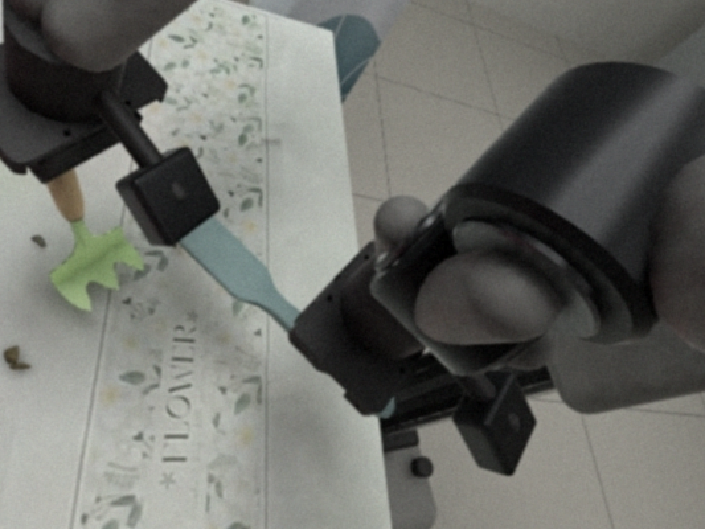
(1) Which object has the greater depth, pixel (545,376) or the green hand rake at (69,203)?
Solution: Pixel (545,376).
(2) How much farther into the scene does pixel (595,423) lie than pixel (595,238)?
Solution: 61.2 inches.
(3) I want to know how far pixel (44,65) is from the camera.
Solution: 8.0 inches.
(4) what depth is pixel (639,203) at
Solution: 4.8 inches.
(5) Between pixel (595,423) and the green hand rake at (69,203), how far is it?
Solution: 67.3 inches.
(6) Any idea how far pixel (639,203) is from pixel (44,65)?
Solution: 9.2 inches.
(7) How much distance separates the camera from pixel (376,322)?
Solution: 10.3 inches.
